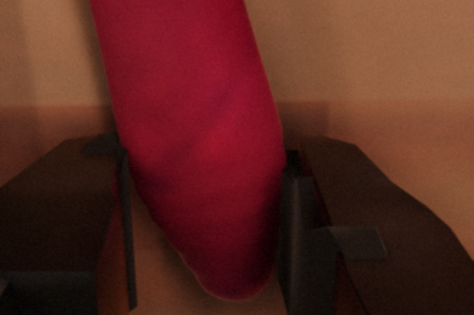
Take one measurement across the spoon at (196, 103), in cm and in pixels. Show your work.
Real size ≈ 2.2 cm
Edge pixels: (116, 123), (270, 86)
Size in the image = √((270 − 116)² + (123 − 86)²) = 158 px
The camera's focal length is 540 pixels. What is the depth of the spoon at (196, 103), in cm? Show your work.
Depth = focal length × real size / size in the image = 540 × 2.2 / 158 = 7.5 cm
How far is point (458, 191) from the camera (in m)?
0.104
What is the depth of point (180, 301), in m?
0.111
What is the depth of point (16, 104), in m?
0.096
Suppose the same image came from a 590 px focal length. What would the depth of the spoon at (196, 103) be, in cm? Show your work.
Depth = focal length × real size / size in the image = 590 × 2.2 / 158 = 8.2 cm
